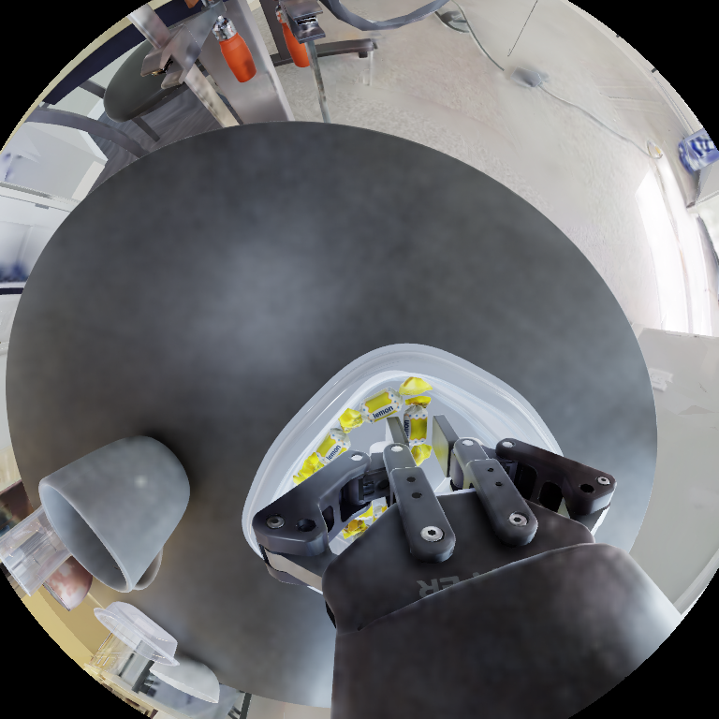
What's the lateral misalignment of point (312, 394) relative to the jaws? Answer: left: 2.5 inches
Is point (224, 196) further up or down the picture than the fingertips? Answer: up
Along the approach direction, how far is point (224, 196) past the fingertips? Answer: 0.8 inches
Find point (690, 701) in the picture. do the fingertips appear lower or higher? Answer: higher
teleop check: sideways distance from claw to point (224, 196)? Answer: left: 5.0 inches
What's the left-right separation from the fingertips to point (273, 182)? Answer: left: 3.5 inches
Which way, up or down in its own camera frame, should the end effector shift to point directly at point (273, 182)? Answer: up
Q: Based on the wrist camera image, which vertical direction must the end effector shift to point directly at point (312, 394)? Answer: up
